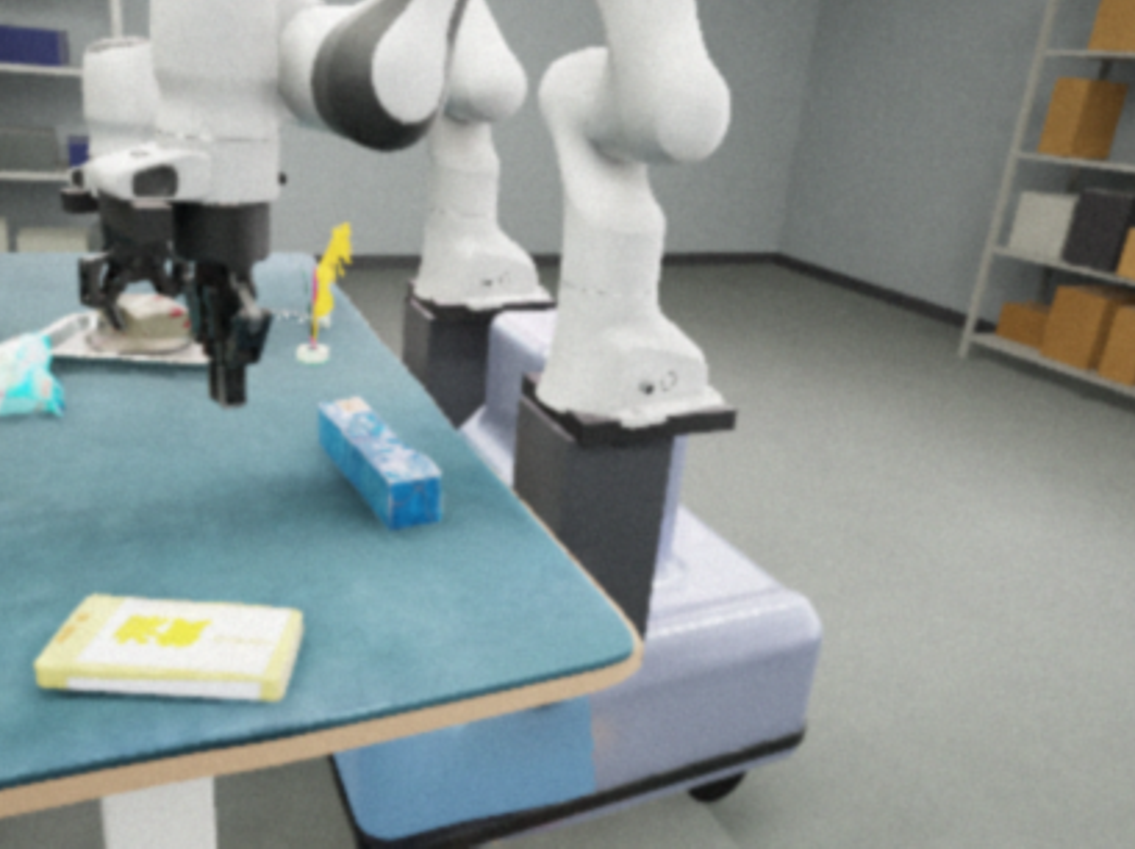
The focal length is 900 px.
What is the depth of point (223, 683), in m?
0.55
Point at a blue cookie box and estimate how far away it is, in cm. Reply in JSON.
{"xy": [403, 481], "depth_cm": 75.1}
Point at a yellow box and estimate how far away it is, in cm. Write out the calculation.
Pixel: (117, 642)
Edge pixels: (52, 640), (296, 655)
Span in pixels = √((296 - 52)² + (655 - 640)²) = 244 px
True span ≈ 15.1 cm
Depth = focal length · true span / span in pixels = 900 · 15.1 / 244 = 55.7 cm
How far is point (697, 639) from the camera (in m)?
1.26
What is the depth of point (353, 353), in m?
1.21
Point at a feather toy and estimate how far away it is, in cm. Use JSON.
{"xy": [312, 356], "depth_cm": 114.9}
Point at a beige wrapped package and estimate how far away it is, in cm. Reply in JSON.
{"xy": [156, 326], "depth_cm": 108.8}
